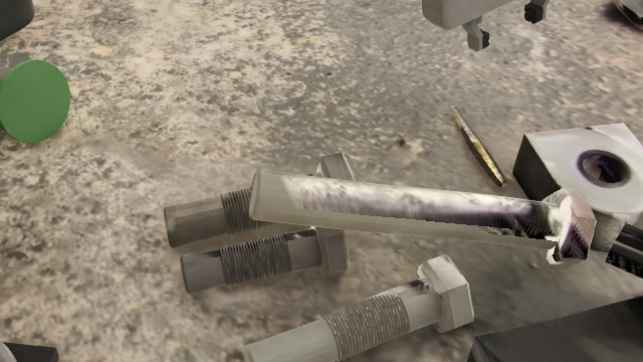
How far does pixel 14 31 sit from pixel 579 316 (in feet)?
2.805

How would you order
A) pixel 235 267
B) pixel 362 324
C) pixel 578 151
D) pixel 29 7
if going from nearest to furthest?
1. pixel 362 324
2. pixel 235 267
3. pixel 578 151
4. pixel 29 7

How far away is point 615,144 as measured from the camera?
0.888 metres

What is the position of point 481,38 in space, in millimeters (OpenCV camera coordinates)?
(165, -146, 792)

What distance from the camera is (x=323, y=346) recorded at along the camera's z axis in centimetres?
67.9

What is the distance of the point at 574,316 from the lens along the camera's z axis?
27.48 inches

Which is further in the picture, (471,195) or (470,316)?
(471,195)

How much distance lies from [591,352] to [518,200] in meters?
0.169

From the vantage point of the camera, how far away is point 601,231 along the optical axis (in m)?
0.824

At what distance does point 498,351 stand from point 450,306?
0.198 ft

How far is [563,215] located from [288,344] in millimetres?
305

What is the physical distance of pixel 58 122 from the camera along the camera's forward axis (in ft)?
3.085

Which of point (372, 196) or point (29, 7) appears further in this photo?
point (29, 7)

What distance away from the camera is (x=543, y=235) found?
76.4cm

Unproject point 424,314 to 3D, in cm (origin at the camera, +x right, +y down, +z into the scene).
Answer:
(9.5, 12.2, 70.8)

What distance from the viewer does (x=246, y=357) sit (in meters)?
0.679

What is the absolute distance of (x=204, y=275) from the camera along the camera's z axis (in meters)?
0.746

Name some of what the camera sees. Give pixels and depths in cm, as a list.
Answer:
- big steel bolt [561, 229]: 76.6 cm
- smaller steel bolt [205, 212]: 79.0 cm
